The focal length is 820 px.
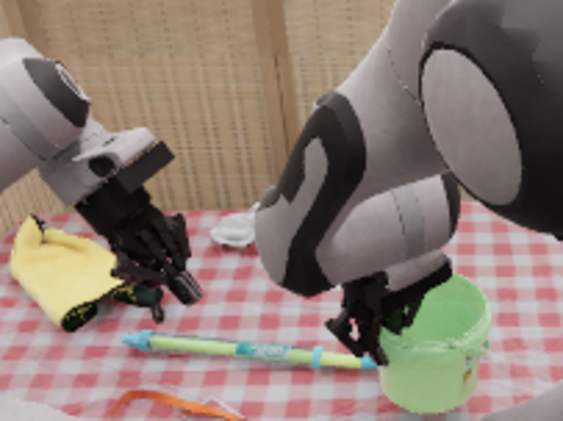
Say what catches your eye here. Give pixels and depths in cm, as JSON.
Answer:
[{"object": "toy water gun", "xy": [325, 358], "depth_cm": 113.5}, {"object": "yellow cloth", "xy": [65, 289], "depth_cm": 133.6}]

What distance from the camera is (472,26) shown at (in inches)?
11.68

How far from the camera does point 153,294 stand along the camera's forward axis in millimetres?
1329

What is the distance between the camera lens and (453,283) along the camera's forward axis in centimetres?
99.2

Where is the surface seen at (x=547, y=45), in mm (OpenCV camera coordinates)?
(94, -58, 280)

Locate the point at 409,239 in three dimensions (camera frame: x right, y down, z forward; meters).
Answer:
(0.110, 0.025, 0.685)

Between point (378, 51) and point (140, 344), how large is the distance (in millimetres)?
809

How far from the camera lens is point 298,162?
59.0 centimetres

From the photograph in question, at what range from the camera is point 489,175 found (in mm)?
310

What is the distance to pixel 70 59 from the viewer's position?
1.740m

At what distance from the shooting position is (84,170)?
0.924 meters

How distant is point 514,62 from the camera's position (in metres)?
0.283
